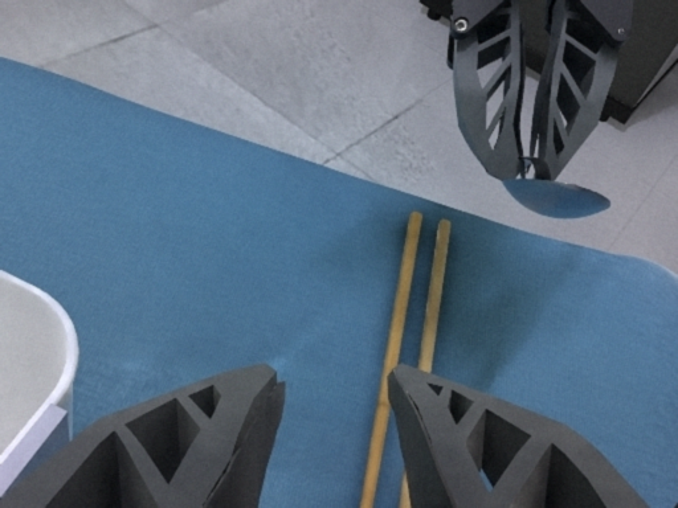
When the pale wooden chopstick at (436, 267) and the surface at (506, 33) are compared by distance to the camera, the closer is the surface at (506, 33).
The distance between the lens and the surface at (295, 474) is 12.0 inches.
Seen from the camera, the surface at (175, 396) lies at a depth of 4.2 inches.
